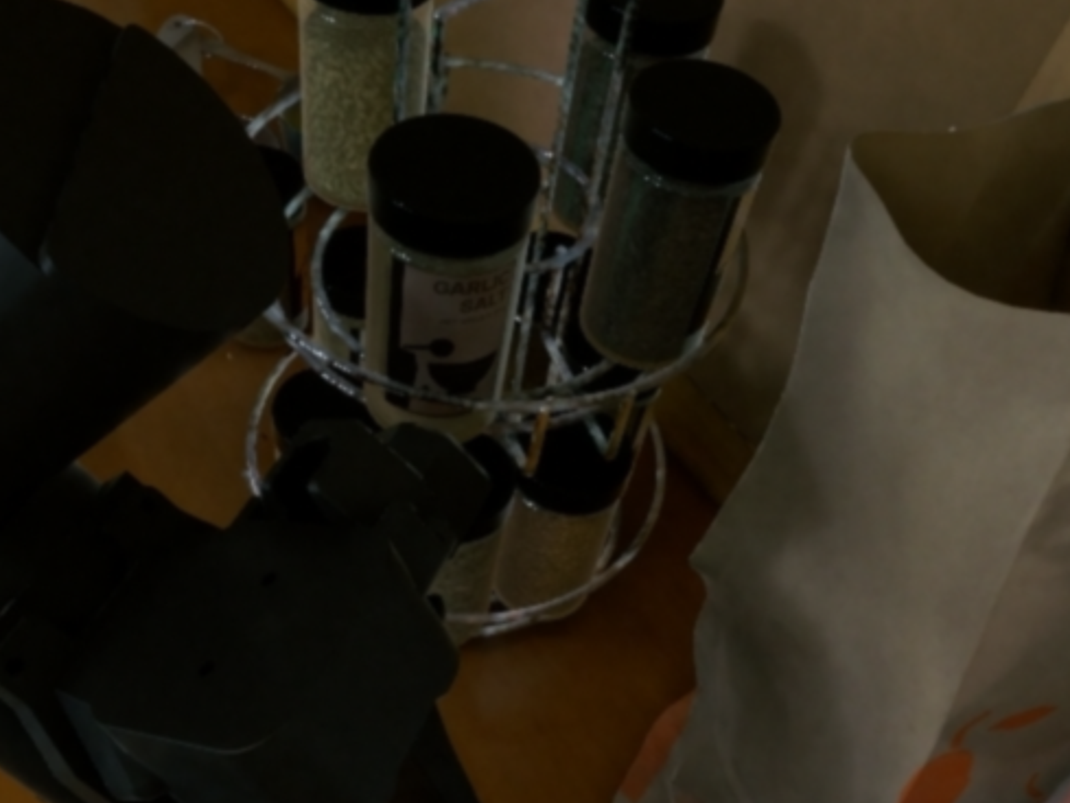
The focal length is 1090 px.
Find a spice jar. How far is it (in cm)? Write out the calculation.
Pixel: (646, 241)
Edges: (595, 242), (724, 278)
Size in pixels = sqrt((724 - 595)**2 + (278 - 242)**2) = 134 px
True size ~ 4.2 cm
Distance from the camera = focal length * true size / size in pixels = 1090 * 4.2 / 134 = 34.2 cm
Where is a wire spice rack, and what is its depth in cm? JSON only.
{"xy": [519, 405], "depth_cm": 31.1}
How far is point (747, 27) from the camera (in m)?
0.409
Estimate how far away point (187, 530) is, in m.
0.221
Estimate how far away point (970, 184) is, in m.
0.258
